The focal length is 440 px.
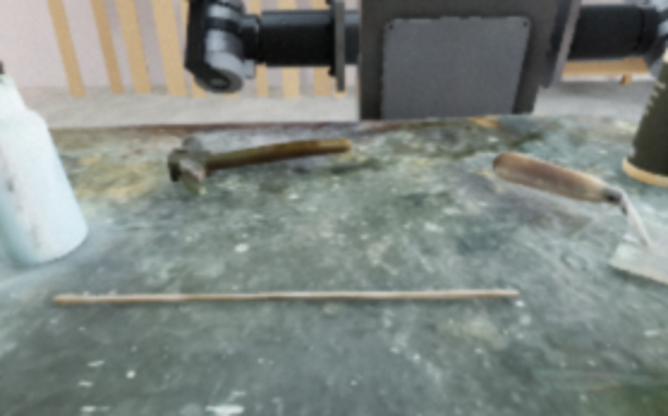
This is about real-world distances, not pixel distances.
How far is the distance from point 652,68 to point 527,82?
227 millimetres

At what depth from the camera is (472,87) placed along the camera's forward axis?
0.734 metres

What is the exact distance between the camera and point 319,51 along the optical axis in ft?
2.468

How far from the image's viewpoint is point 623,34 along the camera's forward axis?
0.736 metres

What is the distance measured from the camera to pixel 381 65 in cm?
72.1

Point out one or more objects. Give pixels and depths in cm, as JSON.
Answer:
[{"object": "scraper", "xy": [650, 257], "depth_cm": 36.4}]

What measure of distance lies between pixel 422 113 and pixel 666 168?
0.375 m

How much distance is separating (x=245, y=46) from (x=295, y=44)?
8.5 cm

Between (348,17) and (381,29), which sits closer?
(381,29)

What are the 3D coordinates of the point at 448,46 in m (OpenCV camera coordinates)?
(0.182, -0.251, 0.702)

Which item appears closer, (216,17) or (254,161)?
(254,161)

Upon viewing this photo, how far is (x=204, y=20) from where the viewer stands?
73.0 cm

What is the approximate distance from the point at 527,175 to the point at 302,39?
1.561 ft

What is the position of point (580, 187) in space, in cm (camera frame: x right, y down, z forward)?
(21.8, -1.7, 38.5)

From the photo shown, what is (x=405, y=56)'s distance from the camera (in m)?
0.710

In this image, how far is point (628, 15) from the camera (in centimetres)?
73.3

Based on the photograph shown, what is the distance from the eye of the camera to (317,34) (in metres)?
0.740

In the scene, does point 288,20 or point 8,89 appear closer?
point 8,89
